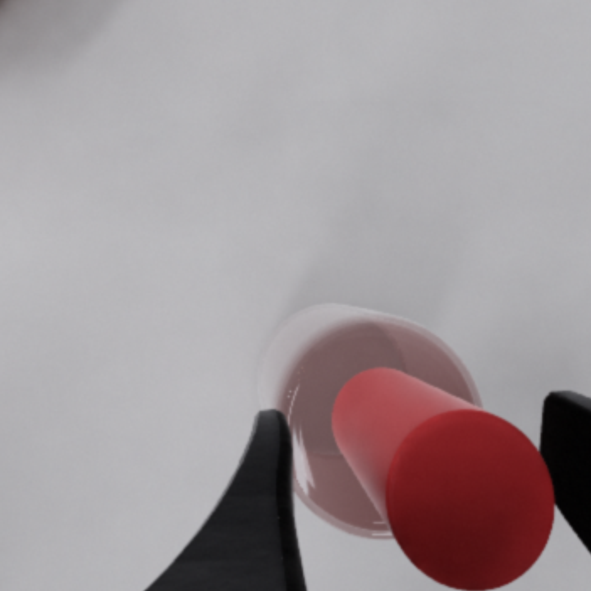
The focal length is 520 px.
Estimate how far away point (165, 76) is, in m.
0.251
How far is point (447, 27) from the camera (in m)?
0.259
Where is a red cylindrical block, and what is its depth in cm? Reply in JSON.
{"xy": [404, 445], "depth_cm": 8.5}
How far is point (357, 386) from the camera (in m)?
0.131
